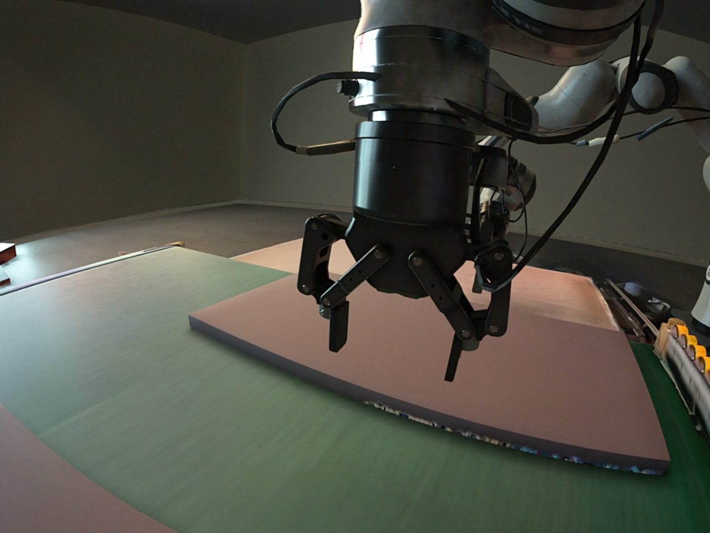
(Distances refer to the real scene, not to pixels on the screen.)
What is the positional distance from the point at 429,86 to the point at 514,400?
0.963 feet

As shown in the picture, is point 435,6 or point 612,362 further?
point 612,362

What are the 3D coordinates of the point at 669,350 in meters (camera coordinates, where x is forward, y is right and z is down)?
(0.363, 0.474, 0.127)

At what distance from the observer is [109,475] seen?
7.85 inches

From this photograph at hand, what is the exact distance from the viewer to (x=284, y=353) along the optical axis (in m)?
0.388

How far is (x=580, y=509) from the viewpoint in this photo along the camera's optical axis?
185 mm

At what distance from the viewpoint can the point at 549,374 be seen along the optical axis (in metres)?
0.345

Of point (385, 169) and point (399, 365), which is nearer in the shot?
point (385, 169)

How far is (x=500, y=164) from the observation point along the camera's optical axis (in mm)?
251

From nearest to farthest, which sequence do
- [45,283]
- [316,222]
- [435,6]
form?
1. [435,6]
2. [316,222]
3. [45,283]

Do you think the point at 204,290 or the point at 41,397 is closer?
the point at 41,397

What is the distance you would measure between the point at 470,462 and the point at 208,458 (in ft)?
0.728

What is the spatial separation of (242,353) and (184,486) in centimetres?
21.5

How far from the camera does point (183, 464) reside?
0.233m

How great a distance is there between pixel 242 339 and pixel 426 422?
0.242m

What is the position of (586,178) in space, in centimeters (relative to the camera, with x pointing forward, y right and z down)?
(15.9, 12.7, -4.8)

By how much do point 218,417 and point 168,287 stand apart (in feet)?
1.371

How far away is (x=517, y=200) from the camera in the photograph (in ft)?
2.493

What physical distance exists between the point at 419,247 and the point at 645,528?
29.2 cm

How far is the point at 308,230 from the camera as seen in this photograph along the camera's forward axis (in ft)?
0.797

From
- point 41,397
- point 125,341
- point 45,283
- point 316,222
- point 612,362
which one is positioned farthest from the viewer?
point 45,283

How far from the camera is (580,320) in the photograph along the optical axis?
25.50 inches

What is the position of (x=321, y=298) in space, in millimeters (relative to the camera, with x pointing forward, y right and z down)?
(254, -24, 24)
